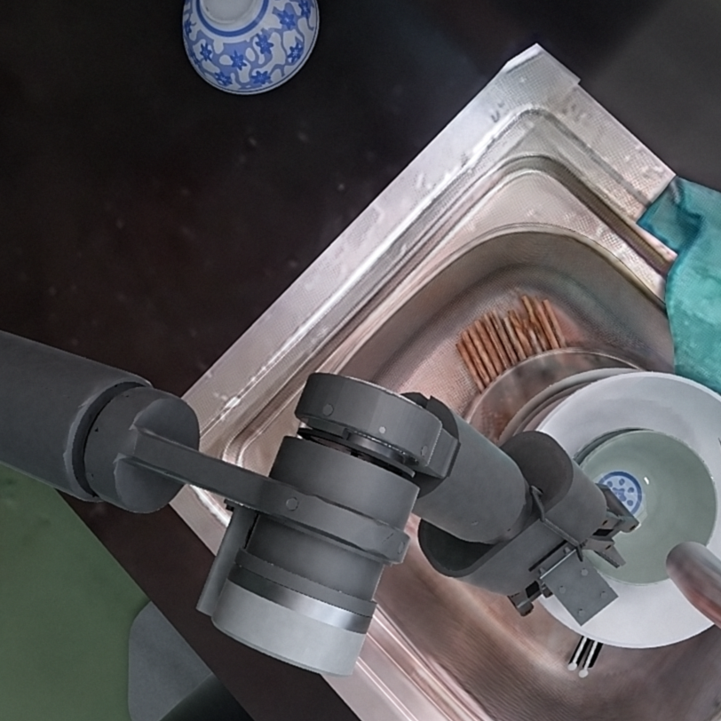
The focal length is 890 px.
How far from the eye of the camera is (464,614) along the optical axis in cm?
81.0

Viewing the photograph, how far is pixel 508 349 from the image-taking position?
0.823 metres

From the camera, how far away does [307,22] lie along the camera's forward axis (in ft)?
2.231

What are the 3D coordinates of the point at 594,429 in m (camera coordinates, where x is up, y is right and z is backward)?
(-0.055, 0.187, -0.711)

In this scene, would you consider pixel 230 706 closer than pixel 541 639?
No

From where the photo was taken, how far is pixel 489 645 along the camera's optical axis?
80.1 cm

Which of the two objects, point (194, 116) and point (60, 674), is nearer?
point (194, 116)

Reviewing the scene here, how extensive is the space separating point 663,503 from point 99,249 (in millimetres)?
491

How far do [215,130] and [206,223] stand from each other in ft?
0.245

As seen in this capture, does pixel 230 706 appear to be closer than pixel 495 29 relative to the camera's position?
No

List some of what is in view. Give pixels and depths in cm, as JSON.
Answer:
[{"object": "steel faucet spout", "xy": [687, 562], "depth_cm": 40.4}]

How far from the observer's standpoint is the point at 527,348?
2.689 feet

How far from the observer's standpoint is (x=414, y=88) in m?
0.679

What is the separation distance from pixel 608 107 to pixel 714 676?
0.441 m

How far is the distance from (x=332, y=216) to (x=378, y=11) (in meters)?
0.164

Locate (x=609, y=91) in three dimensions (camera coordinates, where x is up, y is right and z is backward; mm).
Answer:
(199, 184, -654)

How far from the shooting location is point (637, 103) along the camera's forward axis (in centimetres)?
65.1

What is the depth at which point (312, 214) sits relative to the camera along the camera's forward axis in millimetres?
689
